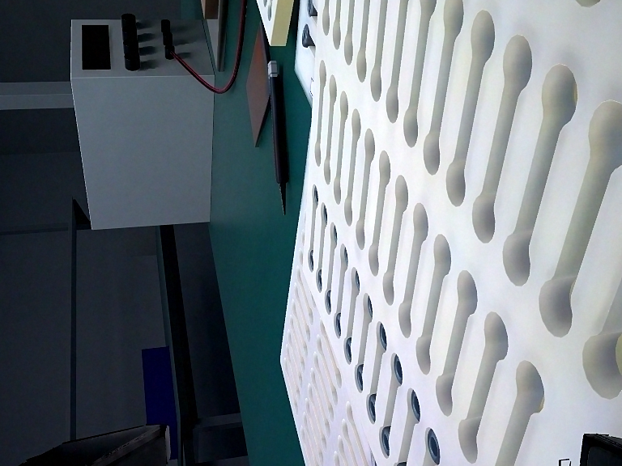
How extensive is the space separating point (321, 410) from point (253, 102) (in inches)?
10.65

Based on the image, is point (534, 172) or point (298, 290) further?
point (298, 290)

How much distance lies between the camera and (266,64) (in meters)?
0.511

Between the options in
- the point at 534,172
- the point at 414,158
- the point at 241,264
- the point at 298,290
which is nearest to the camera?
the point at 534,172

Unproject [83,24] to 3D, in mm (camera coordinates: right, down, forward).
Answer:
(-286, -262, 874)

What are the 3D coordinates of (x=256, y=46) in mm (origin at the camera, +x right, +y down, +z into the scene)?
(-43, -146, 543)

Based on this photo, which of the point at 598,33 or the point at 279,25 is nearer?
the point at 598,33

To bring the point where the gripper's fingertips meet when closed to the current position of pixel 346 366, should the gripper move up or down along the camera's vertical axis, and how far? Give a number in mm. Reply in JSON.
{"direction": "down", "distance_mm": 25}

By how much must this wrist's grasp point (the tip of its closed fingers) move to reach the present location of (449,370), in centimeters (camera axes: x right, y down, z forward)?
(2.8, 0.7, 8.8)

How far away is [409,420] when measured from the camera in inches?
8.78

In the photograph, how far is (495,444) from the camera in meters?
0.163

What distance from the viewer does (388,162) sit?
22.4cm

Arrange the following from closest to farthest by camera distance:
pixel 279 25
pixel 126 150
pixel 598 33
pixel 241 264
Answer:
pixel 598 33 < pixel 279 25 < pixel 241 264 < pixel 126 150

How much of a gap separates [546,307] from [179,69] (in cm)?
75.3

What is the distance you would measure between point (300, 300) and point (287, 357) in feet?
0.236

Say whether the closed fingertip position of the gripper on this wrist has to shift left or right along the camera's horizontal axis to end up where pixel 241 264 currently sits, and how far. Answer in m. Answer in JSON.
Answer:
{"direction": "left", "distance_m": 0.082}

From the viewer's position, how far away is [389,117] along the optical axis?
0.211 m

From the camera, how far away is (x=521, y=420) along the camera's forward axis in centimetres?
15.6

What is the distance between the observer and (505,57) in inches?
5.55

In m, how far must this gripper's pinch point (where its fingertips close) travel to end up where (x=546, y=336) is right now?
0.052

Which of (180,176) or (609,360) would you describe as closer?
(609,360)

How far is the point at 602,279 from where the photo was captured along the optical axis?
0.117 metres

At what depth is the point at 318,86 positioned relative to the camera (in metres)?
0.289

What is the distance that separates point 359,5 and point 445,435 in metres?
0.137

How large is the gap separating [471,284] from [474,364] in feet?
0.066

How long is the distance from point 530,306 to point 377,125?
0.098 meters

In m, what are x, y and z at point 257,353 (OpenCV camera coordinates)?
(-0.051, 0.117, 0.675)
